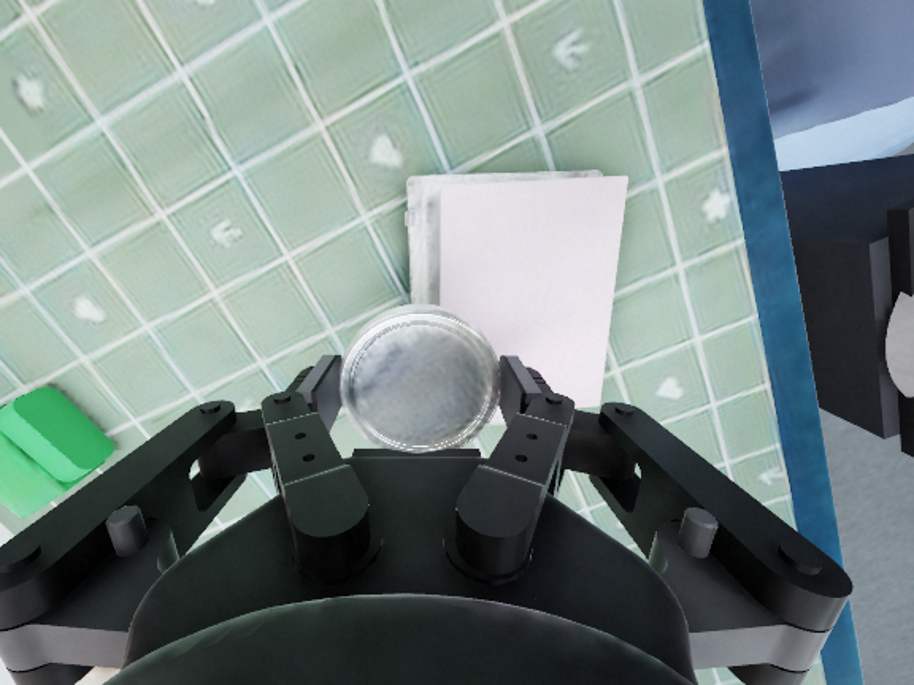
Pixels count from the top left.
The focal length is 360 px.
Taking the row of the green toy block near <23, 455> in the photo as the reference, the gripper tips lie above it.
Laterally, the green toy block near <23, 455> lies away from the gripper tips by 0.232 meters left.
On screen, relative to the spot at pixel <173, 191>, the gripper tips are lower.
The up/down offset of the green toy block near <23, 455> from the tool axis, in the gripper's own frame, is 0.067 meters down.
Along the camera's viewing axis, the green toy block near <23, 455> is 0.211 meters out.
